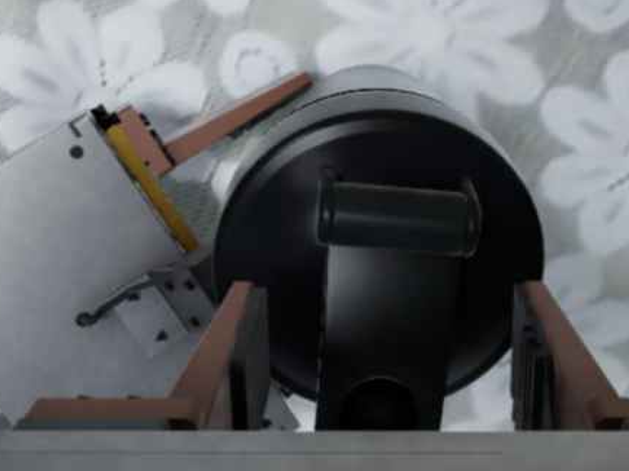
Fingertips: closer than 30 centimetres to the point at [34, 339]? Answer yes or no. yes
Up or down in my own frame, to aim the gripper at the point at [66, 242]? In the gripper's frame, the vertical direction toward the point at [66, 242] is down.
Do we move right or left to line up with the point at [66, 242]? From the hand's current position, the point at [66, 242] is to the left.
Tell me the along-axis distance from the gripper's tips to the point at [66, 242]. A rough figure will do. Depth-wise, along the approach, the point at [66, 242] lies in front of the fingers by 11 centimetres.
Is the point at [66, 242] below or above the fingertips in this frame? In the frame, the point at [66, 242] is above the fingertips.
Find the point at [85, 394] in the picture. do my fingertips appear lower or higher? The fingertips are higher in the picture.
